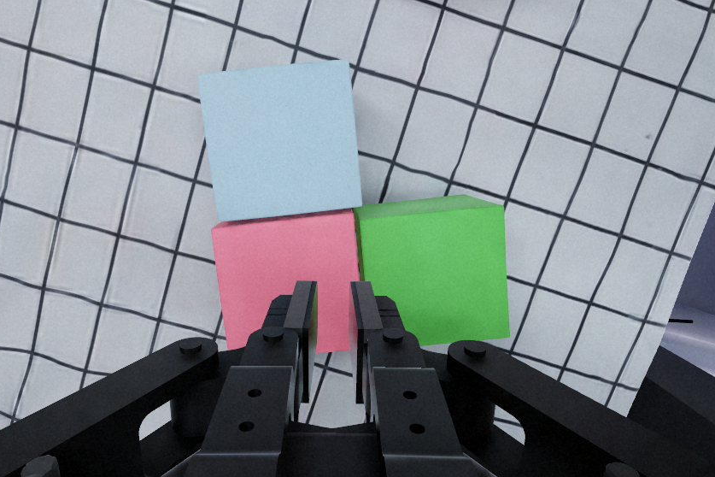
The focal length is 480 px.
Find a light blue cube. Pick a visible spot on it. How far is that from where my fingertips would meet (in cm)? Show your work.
Where the fingertips would meet: pixel (333, 317), depth ≈ 15.4 cm
Light blue cube: pixel (305, 110), depth ≈ 22.6 cm
Forward = object depth - fingertip depth = 22.6 - 15.4 = 7.2 cm
Right of the fingertips ≈ -1.3 cm
Down from the fingertips ≈ -8.5 cm
Distance = √(forward² + right² + down²) = √(7.2² + (-1.3)² + (-8.5)²) = 11.2 cm
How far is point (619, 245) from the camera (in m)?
0.305
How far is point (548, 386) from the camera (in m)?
0.096
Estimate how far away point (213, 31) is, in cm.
28.4
